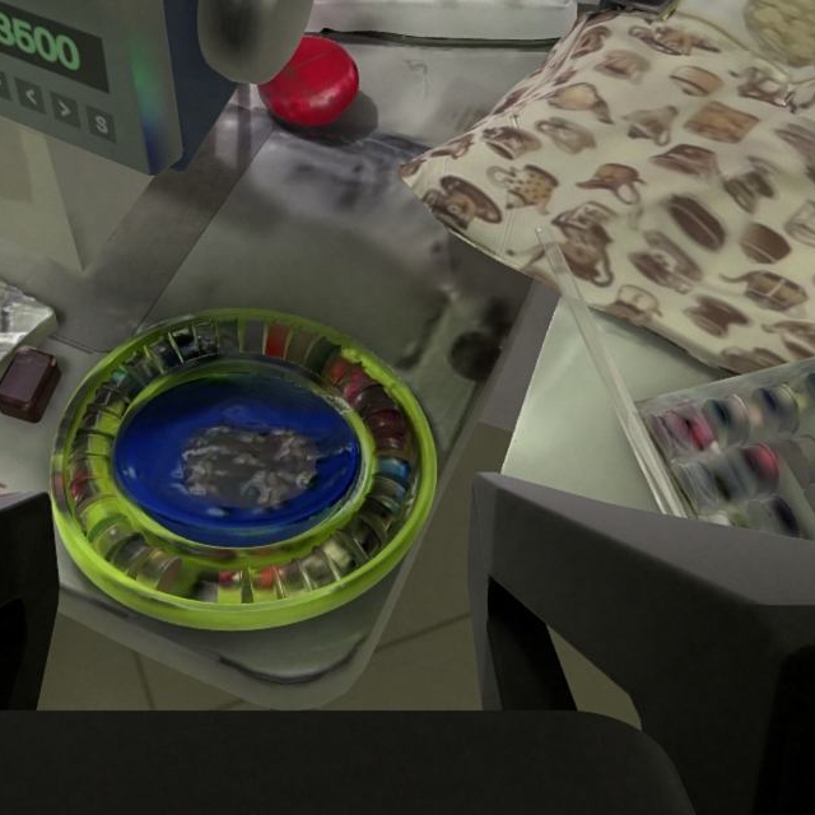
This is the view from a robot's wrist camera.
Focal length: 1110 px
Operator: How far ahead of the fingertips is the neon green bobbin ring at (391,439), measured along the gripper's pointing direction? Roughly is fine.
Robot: 32 cm
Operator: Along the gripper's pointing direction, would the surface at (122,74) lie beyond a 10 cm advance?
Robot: Yes
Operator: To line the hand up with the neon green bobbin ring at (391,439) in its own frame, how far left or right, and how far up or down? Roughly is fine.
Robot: Right 4 cm, down 13 cm
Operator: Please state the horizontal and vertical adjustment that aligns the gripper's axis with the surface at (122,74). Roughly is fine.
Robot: Left 6 cm, up 2 cm
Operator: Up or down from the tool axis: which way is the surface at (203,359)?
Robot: Down
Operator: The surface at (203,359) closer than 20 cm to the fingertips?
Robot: No
